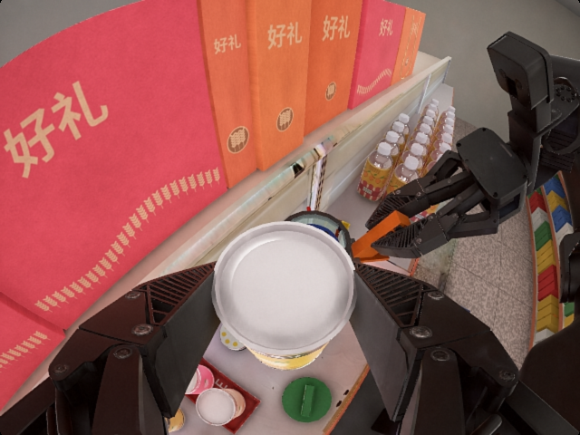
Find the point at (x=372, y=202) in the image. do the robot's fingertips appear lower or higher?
Lower
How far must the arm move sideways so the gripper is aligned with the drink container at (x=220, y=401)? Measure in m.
Left 0.101 metres
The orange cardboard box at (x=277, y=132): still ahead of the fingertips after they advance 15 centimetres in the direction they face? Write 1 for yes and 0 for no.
1
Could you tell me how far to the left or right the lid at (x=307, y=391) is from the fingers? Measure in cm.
Right 3.3 centimetres
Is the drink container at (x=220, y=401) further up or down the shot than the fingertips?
Down
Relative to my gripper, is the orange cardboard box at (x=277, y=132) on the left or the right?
Left
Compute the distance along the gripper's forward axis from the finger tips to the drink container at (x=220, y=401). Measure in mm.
Roughly 141 millimetres
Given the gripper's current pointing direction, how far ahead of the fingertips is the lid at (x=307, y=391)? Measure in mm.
Roughly 208 millimetres
